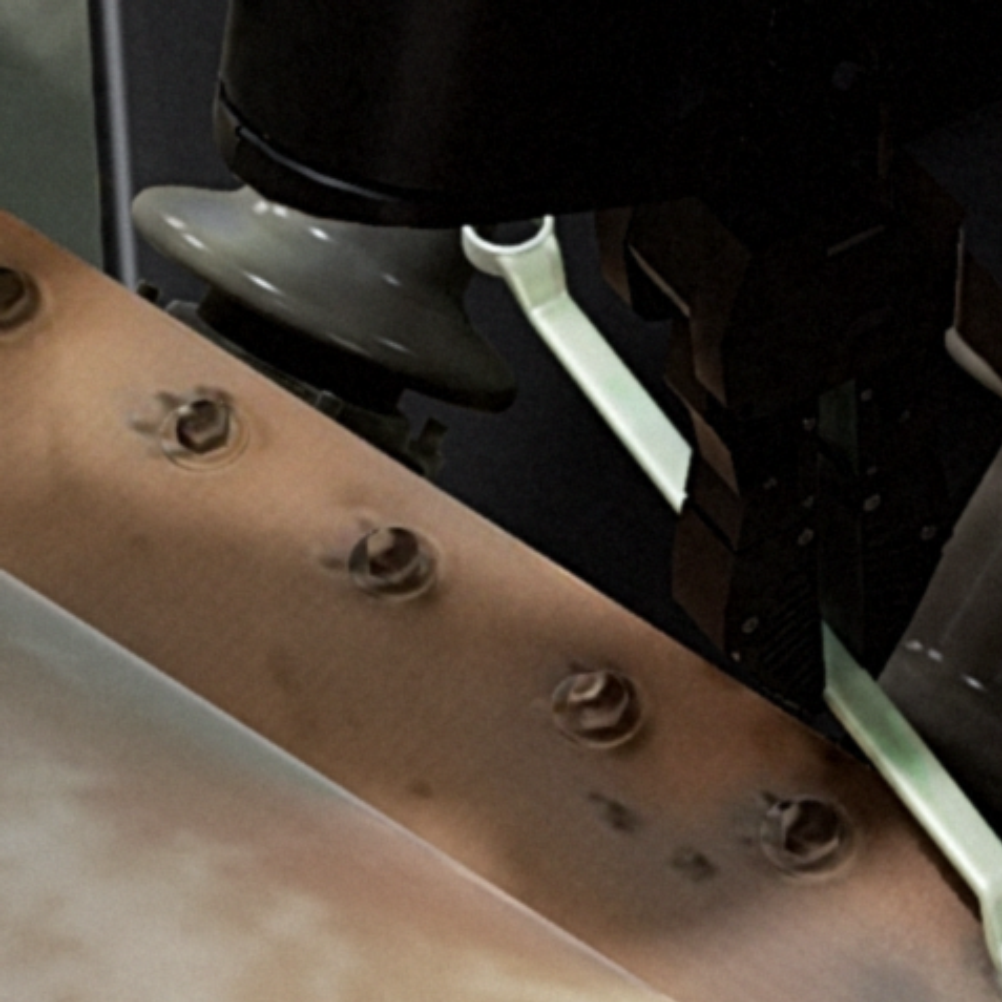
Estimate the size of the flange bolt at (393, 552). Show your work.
Real size ~ 1.6 cm
Opposite edges: (393, 527), (393, 583)
Apparent size = 583 - 527 = 56 px
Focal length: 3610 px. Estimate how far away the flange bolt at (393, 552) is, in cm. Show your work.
Depth = focal length * real size / apparent size = 3610 * 1.6 / 56 = 103.1 cm
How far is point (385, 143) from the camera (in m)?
0.72
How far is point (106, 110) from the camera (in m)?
1.59
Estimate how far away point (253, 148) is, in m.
0.73
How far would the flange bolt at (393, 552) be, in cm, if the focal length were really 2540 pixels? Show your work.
Depth = focal length * real size / apparent size = 2540 * 1.6 / 56 = 72.6 cm
